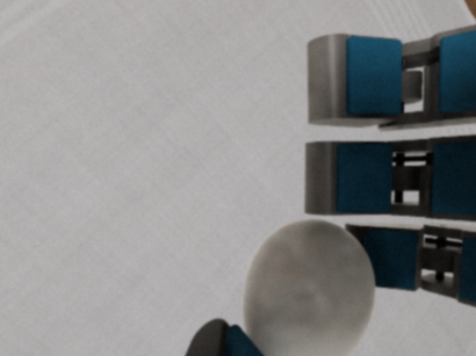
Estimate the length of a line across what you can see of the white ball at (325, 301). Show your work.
Physical size: about 4.5 cm
Opposite edges: (241, 301), (374, 301)
Apparent size = 374 - 241 = 133 px
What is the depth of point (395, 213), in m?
0.119
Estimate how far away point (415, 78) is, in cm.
11.1
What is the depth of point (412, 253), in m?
0.128
